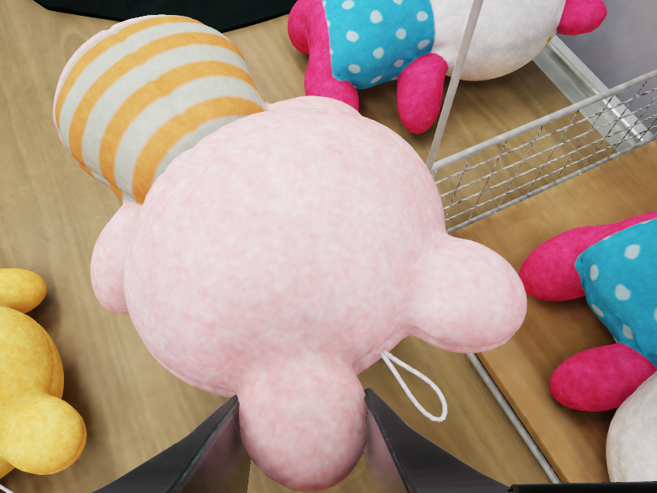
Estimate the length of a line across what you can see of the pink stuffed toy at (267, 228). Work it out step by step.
Actual span ≈ 9.7 cm
Edges: (145, 346), (378, 122)
Apparent span = sqrt((378 - 145)^2 + (346 - 122)^2) = 323 px
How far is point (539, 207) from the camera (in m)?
0.298
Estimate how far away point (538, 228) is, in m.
0.293
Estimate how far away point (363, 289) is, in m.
0.132
